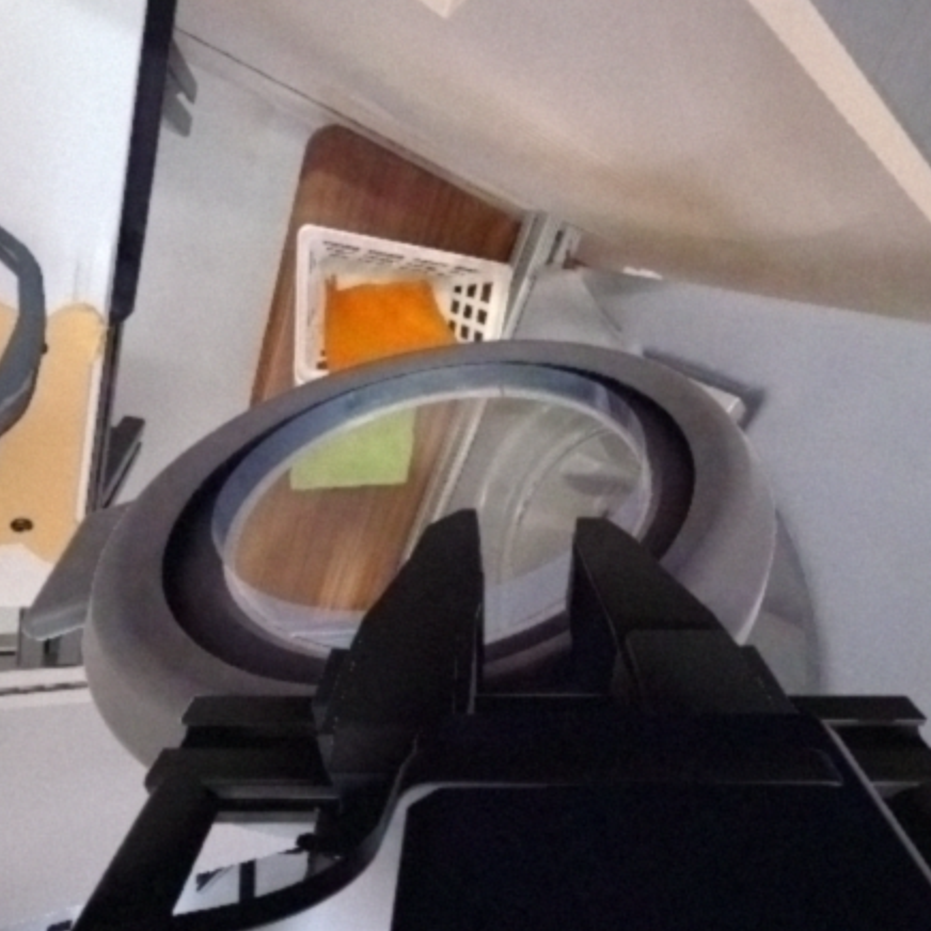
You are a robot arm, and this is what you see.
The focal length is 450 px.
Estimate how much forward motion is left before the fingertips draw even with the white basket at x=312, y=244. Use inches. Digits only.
9.0

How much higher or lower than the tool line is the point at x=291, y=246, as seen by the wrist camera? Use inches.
1.9 up

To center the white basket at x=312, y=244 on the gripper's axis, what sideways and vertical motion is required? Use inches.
4.6 left; 2.0 up

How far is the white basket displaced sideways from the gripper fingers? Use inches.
4.6 left

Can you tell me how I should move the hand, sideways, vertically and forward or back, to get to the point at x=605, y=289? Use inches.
2.8 right; 1.0 up; 8.9 forward

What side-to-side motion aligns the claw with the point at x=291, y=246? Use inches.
5.8 left

